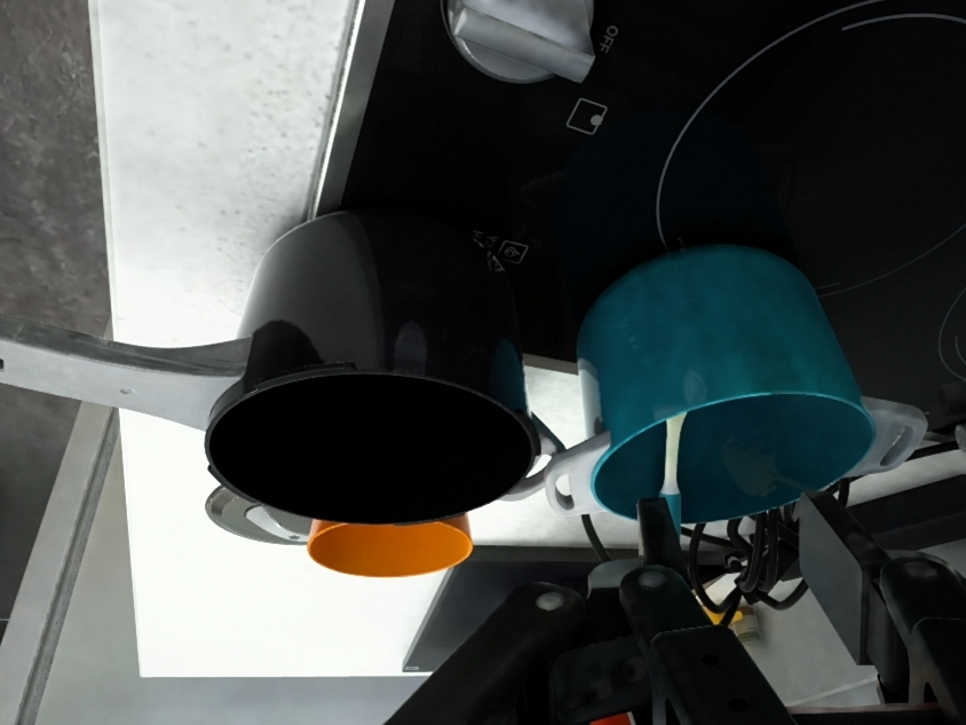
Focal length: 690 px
In the camera picture, the vertical way to aim at pixel (x=321, y=375) is up.
To be in line with pixel (x=321, y=375), the fingertips should slide 0.113 m to the left.
Projected onto the approach axis, the distance from the fingertips to the black pot at (x=422, y=395) comes to 0.154 m.
Depth-wise, along the approach, pixel (x=181, y=525) lies in front of the fingers by 0.266 m.
The left/right displacement of the black pot at (x=422, y=395) relative to the tool tip is 0.111 m to the left.
Along the gripper's pointing direction, pixel (x=321, y=375) lies ahead of the fingertips by 0.035 m.
